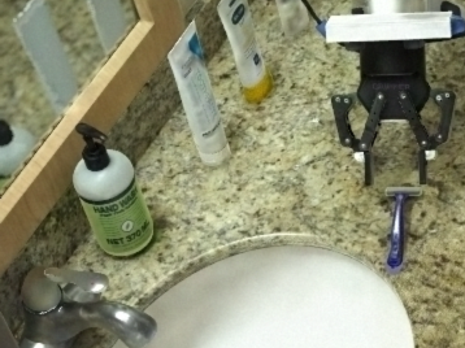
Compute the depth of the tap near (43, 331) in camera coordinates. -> 1.55 m.
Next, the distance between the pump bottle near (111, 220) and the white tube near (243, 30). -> Approximately 0.30 m.
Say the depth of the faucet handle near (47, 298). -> Around 1.53 m.
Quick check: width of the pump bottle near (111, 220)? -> Roughly 0.07 m.
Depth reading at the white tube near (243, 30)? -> Close to 1.74 m.
